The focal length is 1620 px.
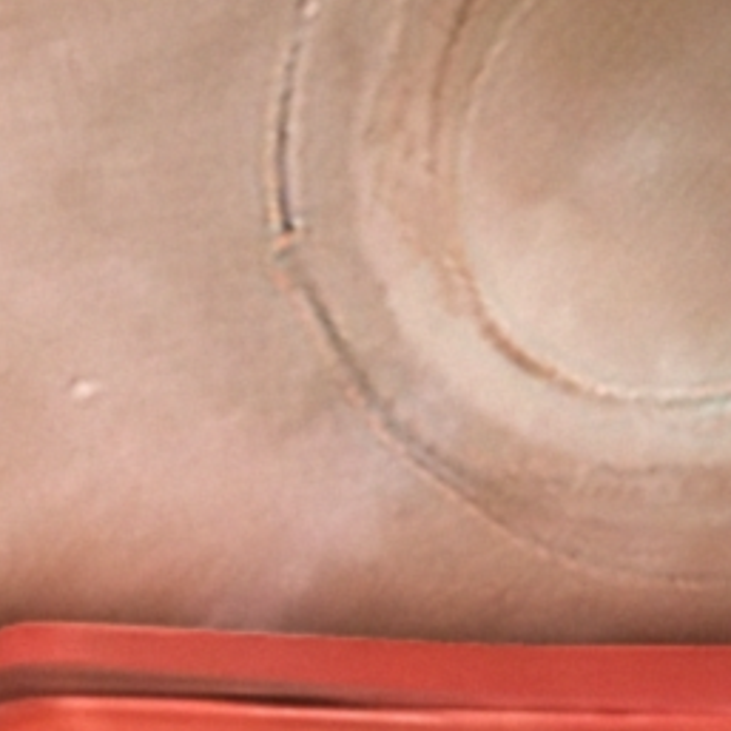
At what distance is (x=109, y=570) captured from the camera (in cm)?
19.8

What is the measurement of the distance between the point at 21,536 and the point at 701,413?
0.085m

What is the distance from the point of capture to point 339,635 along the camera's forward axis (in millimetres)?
207

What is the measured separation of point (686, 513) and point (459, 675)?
3.7cm

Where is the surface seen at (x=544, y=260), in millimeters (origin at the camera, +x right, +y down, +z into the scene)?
(21, -13, 196)

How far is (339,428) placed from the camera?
19.8 cm

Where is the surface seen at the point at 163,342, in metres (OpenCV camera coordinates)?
(-0.024, -0.003, 0.190)

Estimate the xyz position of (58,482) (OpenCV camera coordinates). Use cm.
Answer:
(-3.7, 1.4, 19.3)

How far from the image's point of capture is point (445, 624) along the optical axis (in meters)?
0.209

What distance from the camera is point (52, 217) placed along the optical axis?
0.182m

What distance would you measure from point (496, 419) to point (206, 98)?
0.054m

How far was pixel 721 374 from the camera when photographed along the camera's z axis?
20.5 centimetres

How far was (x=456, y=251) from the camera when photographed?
0.634 ft

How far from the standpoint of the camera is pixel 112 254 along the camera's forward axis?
18.5 cm

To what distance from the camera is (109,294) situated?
7.34 inches
